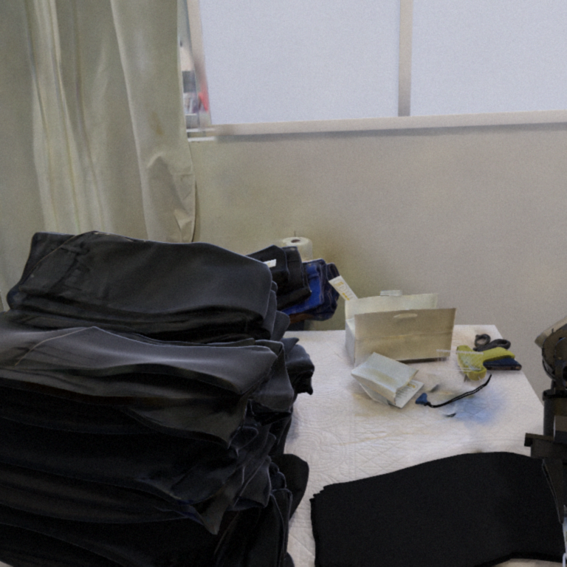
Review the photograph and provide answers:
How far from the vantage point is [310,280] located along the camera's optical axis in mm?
1527

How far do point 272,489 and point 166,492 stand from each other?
0.662 feet

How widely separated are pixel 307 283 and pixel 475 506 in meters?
0.79

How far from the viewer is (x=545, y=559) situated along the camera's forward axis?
0.74 metres

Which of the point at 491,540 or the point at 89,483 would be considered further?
the point at 491,540

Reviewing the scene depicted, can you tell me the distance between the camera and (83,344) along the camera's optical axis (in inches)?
30.28

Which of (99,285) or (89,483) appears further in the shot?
(99,285)

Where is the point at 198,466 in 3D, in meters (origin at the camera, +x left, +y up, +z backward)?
(0.103, -0.221, -0.655)

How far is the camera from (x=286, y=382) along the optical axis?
783 millimetres

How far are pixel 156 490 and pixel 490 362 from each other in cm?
83.1

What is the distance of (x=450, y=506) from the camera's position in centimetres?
81.7

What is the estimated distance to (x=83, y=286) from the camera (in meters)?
0.92

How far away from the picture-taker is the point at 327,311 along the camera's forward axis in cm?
145.7

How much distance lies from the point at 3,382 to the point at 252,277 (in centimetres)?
43.6

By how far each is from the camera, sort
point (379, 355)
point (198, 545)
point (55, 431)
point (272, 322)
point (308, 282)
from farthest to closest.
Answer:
1. point (308, 282)
2. point (379, 355)
3. point (272, 322)
4. point (55, 431)
5. point (198, 545)

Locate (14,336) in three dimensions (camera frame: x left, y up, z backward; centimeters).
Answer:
(38.3, -7.5, -77.4)

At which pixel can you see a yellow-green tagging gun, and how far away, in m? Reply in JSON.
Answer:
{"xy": [498, 359], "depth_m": 1.210}

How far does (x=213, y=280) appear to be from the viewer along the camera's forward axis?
0.96m
